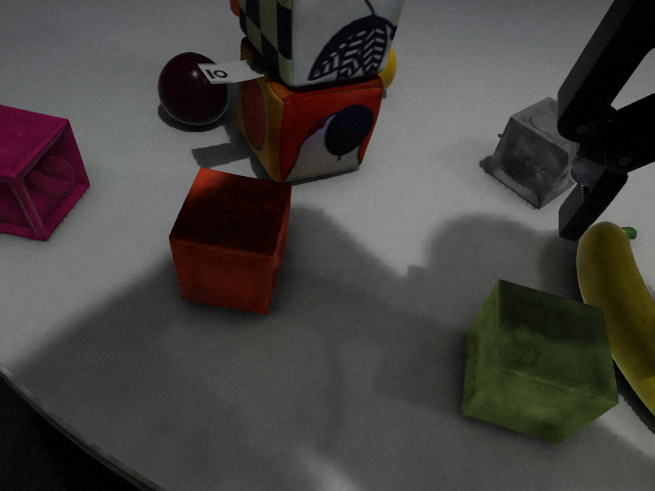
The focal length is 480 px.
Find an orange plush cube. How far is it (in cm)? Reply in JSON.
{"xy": [291, 117], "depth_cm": 30.2}
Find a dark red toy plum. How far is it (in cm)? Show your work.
Pixel: (182, 91)
Opposite edges: (193, 52), (193, 124)
Size in pixels = 124 - 52 = 72 px
Physical size ≈ 5.2 cm
Depth = focal length * physical size / size in pixels = 480 * 5.2 / 72 = 34.7 cm
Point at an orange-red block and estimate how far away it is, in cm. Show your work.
Pixel: (236, 226)
Opposite edges: (215, 305), (239, 175)
Size in pixels = sqrt((239 - 215)^2 + (305 - 175)^2) = 132 px
Physical size ≈ 7.6 cm
Depth = focal length * physical size / size in pixels = 480 * 7.6 / 132 = 27.6 cm
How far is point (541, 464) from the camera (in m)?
0.243
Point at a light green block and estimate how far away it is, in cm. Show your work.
Pixel: (560, 342)
Opposite edges: (466, 343), (617, 387)
Size in pixels = sqrt((617 - 466)^2 + (387 - 343)^2) = 157 px
Physical size ≈ 8.0 cm
Depth = focal length * physical size / size in pixels = 480 * 8.0 / 157 = 24.5 cm
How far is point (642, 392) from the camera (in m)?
0.262
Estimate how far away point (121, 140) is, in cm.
36.1
